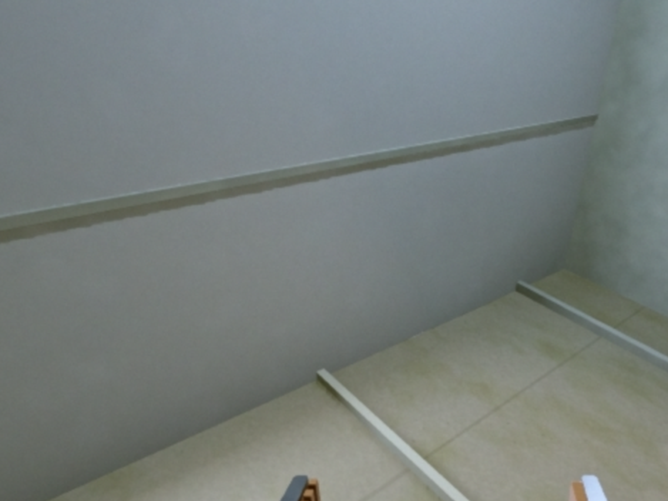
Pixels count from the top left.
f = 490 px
What is the depth value of pixel [254, 255]?
1: 1.78 metres 2: 0.85 metres
-> 1
Which is closer to the camera if you compare pixel [27, 362] and pixel [406, 439]?
1: pixel [27, 362] 2: pixel [406, 439]
-> 1
In this picture, how far from the camera is pixel [341, 286]?
1: 9.65 metres 2: 5.74 metres 3: 2.03 metres 4: 3.41 metres
-> 3
Can you tell me which is farther away, pixel [180, 110] or pixel [378, 107]?
1: pixel [180, 110] 2: pixel [378, 107]
-> 2
For this image, determine the depth of pixel [237, 84].
1: 0.45 metres 2: 1.54 metres 3: 2.85 metres 4: 0.83 metres
-> 2
Tell me how far it is between pixel [406, 439] and pixel [180, 110].
1: 1.31 metres 2: 0.77 metres 3: 0.27 metres 4: 0.46 metres
-> 1
Quick check: how far is pixel [237, 84] from pixel [254, 255]?
1: 0.25 metres 2: 0.54 metres
-> 2
